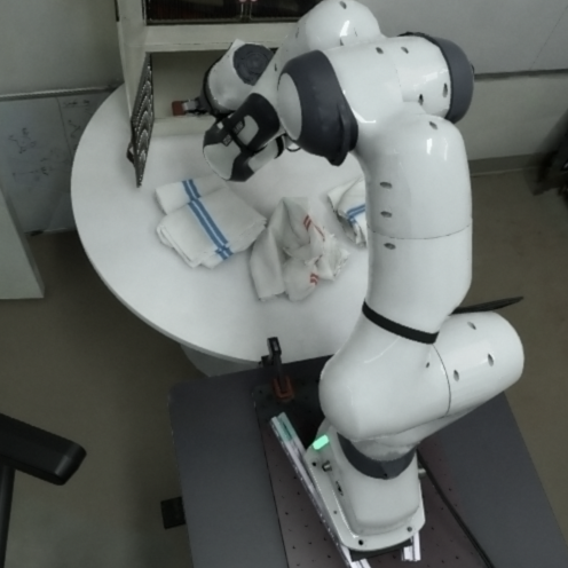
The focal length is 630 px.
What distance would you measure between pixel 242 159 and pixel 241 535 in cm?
58.1

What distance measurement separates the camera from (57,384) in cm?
191.7

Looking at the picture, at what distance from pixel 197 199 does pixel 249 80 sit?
0.438 meters

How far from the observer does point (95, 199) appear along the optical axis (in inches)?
53.88

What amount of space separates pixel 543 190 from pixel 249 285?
68.90 inches

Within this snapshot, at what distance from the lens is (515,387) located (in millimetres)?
2110

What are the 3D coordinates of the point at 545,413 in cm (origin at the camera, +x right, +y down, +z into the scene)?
(87.7, 43.5, 207.8)

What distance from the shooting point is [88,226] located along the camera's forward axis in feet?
4.381

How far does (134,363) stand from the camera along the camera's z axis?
197.8 cm

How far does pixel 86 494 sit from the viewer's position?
1.782 metres

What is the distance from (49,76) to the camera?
164.7cm

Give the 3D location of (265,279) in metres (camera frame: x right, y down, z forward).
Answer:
(-0.038, -0.009, 1.302)

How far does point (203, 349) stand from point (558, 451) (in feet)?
4.489

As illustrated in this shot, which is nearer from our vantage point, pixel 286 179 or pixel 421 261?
pixel 421 261

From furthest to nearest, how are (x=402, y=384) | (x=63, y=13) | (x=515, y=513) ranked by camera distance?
(x=63, y=13) > (x=515, y=513) > (x=402, y=384)

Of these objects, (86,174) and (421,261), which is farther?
(86,174)

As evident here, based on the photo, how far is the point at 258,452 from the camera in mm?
1065
